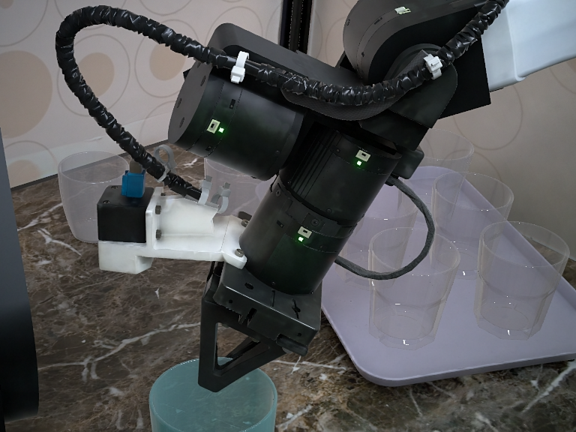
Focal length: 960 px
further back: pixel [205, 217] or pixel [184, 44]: pixel [205, 217]
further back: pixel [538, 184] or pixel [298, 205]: pixel [538, 184]
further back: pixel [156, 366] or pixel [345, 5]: pixel [345, 5]
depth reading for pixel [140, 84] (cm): 124.1
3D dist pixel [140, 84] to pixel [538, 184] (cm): 51.8
